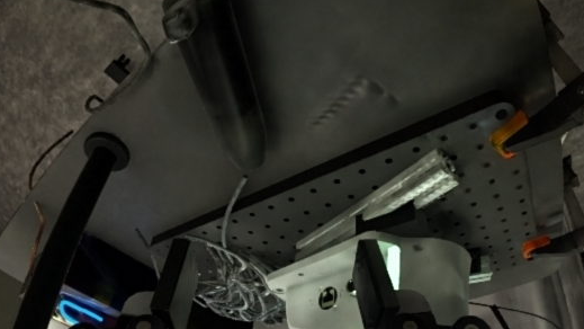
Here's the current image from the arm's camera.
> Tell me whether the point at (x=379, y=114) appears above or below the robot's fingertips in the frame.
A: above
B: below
A
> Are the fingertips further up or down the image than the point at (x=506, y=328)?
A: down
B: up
B
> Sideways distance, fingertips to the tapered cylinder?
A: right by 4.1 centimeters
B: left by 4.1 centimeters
B
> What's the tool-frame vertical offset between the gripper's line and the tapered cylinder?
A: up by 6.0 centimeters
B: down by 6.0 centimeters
A
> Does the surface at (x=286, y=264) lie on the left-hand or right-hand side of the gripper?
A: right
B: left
A
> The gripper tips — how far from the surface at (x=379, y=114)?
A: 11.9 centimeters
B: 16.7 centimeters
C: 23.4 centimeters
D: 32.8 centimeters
B
